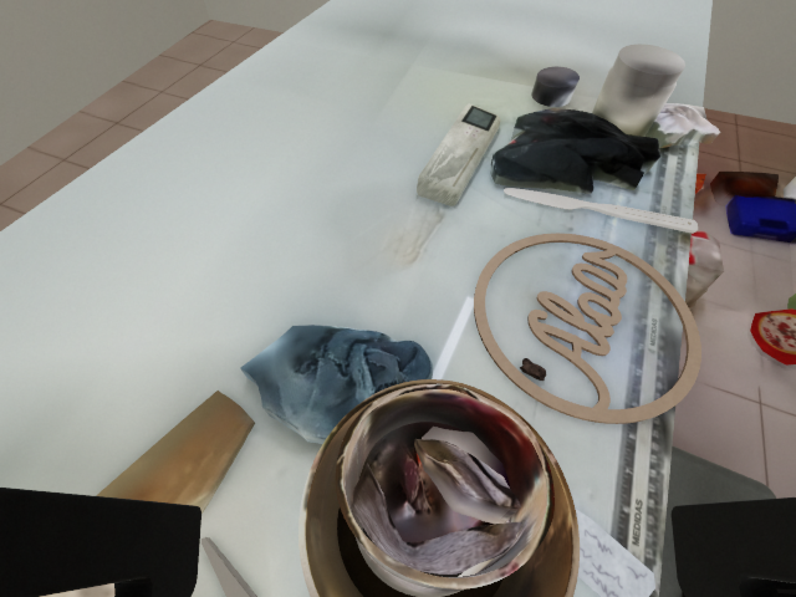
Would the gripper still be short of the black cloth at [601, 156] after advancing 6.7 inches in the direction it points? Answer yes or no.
yes

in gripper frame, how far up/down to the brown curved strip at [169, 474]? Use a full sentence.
The up/down move of the end effector in its own frame that lines it up with the brown curved strip at [169, 474] is 1.5 inches down.

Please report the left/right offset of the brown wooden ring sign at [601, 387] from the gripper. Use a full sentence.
The lateral move that lines the hand up with the brown wooden ring sign is 5.8 inches right.

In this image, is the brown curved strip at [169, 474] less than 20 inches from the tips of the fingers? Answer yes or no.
yes

